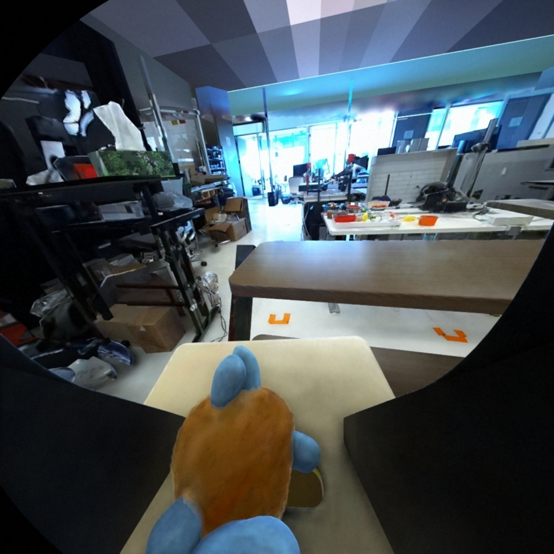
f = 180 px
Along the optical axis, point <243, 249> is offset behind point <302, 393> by 7.4 in.
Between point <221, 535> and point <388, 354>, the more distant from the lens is point <388, 354>.
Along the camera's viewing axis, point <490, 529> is 1.1 in out.
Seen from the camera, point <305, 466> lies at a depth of 2.8 in.
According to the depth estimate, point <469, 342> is 41.3 in from the camera.
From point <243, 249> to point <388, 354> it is 10.3 in.
